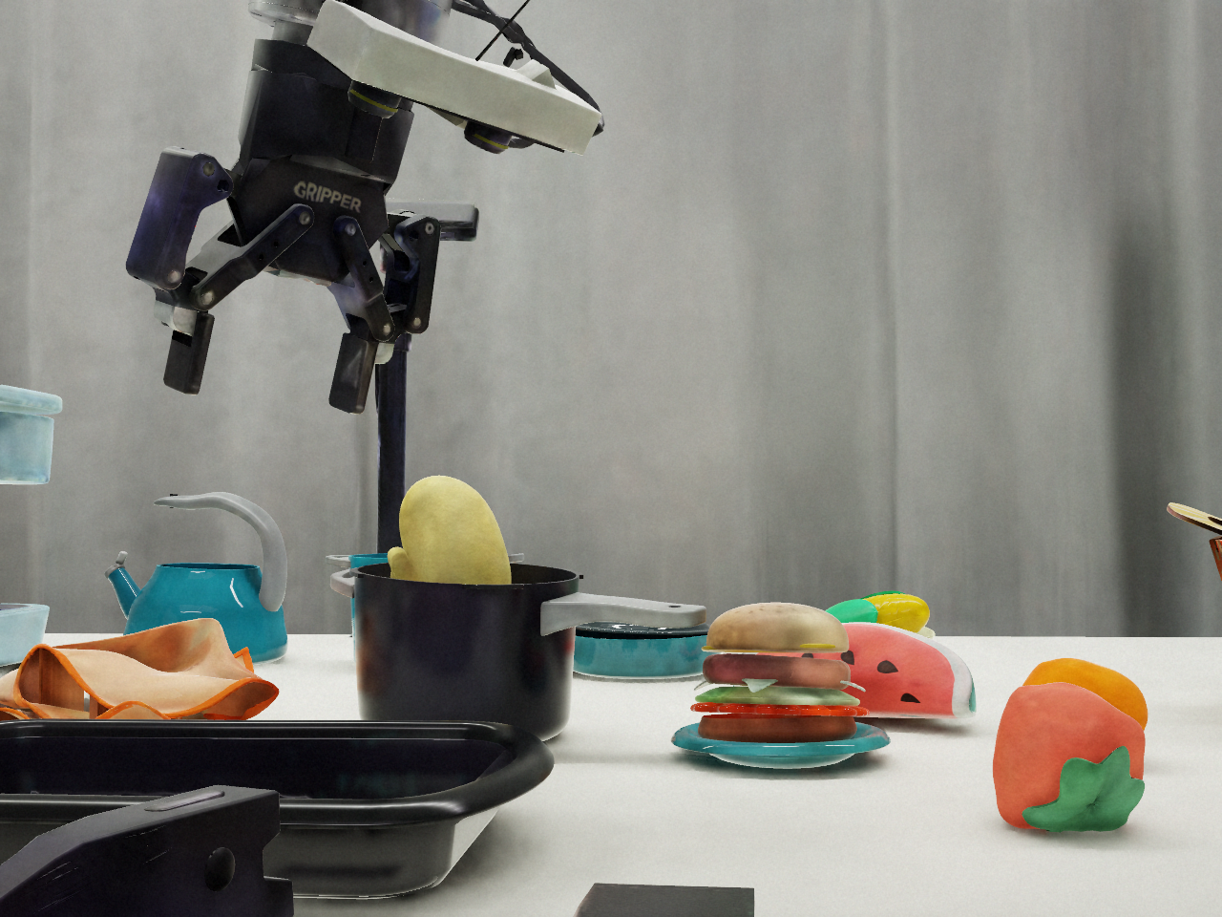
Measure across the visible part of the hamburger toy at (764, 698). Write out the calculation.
Real size ≈ 7.4 cm
Opposite edges: (696, 695), (860, 703)
Apparent size = √((860 - 696)² + (703 - 695)²) = 164 px
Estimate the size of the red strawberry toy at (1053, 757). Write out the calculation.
Real size ≈ 5.1 cm
Opposite edges: (993, 756), (1143, 759)
Apparent size = √((1143 - 993)² + (759 - 756)²) = 150 px
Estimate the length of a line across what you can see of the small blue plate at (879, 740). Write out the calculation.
Real size ≈ 9.4 cm
Opposite edges: (675, 745), (887, 745)
Apparent size = 887 - 675 = 212 px
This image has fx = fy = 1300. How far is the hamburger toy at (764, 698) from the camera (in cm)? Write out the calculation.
Distance from the camera = focal length · real size / apparent size = 1300 · 7.4 / 164 = 58.7 cm
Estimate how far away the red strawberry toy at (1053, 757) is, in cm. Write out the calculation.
Distance from the camera = focal length · real size / apparent size = 1300 · 5.1 / 150 = 44.2 cm
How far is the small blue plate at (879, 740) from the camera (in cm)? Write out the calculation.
Distance from the camera = focal length · real size / apparent size = 1300 · 9.4 / 212 = 57.6 cm
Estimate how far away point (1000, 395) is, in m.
1.28
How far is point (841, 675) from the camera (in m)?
0.59
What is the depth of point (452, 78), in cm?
52.5
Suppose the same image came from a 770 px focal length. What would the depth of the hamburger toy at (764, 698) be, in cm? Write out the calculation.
Distance from the camera = focal length · real size / apparent size = 770 · 7.4 / 164 = 34.7 cm
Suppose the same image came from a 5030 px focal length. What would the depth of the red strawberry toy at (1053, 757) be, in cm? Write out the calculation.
Distance from the camera = focal length · real size / apparent size = 5030 · 5.1 / 150 = 171.0 cm
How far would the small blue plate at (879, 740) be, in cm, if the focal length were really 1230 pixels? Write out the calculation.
Distance from the camera = focal length · real size / apparent size = 1230 · 9.4 / 212 = 54.5 cm
